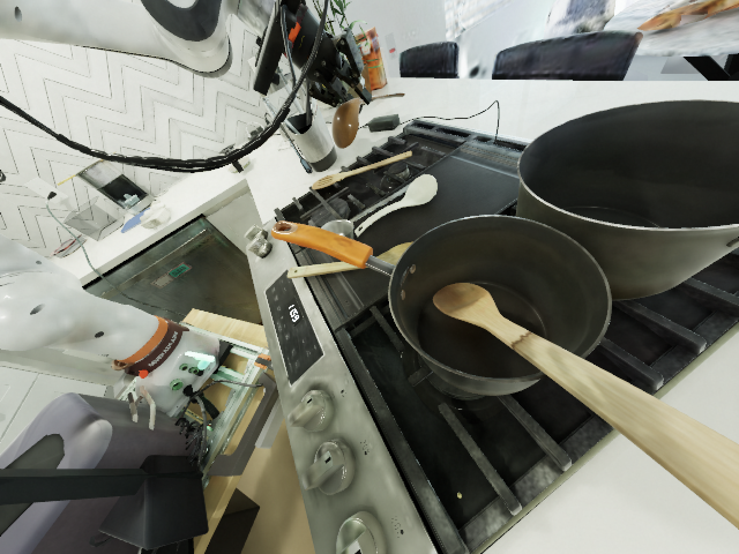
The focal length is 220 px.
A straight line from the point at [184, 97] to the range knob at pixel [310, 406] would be 174.5 cm long.
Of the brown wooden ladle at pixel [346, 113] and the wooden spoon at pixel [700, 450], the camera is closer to the wooden spoon.
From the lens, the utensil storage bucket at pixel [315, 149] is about 72.0 cm away.
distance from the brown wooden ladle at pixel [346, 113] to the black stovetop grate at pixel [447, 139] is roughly 30.2 cm
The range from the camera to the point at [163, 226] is 100.7 cm.
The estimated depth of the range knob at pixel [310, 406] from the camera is 28.8 cm.
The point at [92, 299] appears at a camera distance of 42.7 cm.
